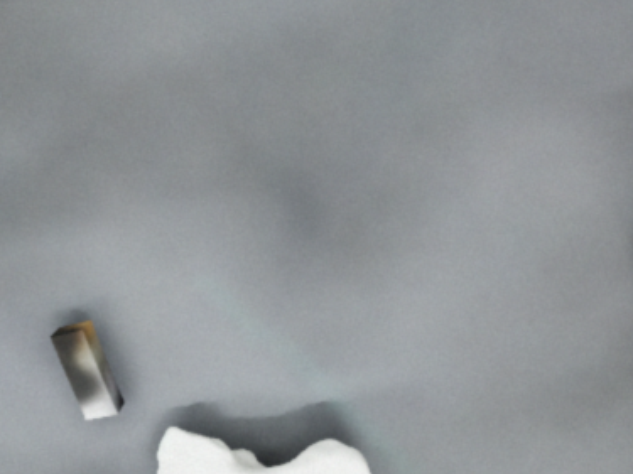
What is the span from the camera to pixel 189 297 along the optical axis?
195mm

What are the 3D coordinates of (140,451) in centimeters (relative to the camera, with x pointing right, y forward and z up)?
(-6.3, 20.9, -7.7)

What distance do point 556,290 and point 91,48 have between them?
166mm

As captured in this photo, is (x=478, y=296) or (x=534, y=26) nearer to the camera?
(x=534, y=26)

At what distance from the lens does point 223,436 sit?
208mm

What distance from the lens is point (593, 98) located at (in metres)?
0.179

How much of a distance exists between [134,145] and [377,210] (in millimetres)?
76

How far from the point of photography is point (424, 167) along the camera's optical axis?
18.5 cm

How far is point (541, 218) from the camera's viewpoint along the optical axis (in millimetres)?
189

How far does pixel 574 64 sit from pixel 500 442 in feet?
0.434

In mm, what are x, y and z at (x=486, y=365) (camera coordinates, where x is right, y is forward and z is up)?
(58, 202, -43)

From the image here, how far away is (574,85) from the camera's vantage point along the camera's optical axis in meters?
0.178

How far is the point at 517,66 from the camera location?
0.177m

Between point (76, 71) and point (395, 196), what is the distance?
10.5 cm

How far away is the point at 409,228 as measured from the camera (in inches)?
7.46
